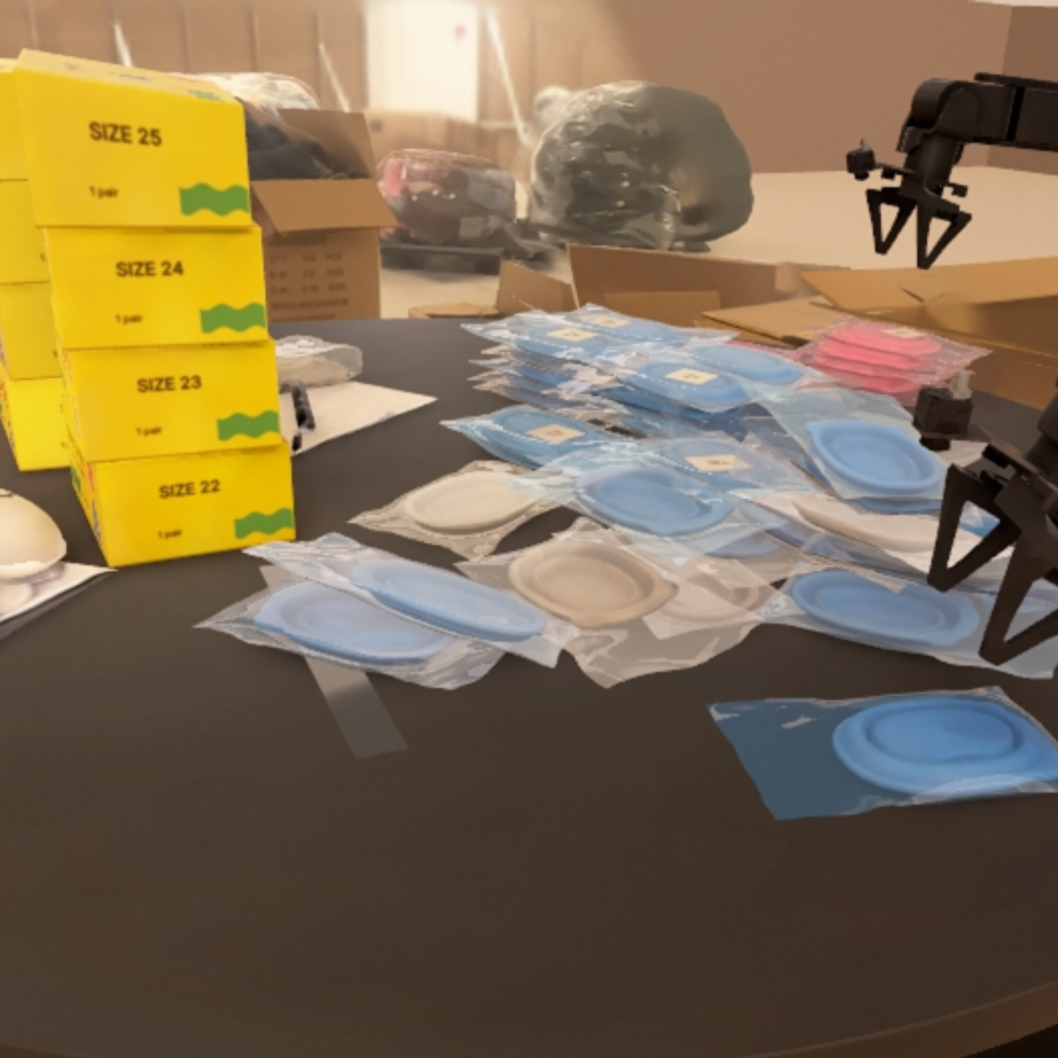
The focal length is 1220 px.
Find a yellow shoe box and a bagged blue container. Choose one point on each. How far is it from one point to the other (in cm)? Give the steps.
Yellow shoe box: at (194, 276), depth ≈ 86.6 cm
Bagged blue container: at (863, 747), depth ≈ 72.4 cm
Offset across the image ≈ 54.9 cm
Depth offset = 86.6 - 72.4 = 14.2 cm
Straight-line distance = sqrt(offset across the image^2 + depth offset^2) = sqrt(54.9^2 + 14.2^2) = 56.7 cm
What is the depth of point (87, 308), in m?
0.844
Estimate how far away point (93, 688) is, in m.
0.762
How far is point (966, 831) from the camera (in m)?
0.678
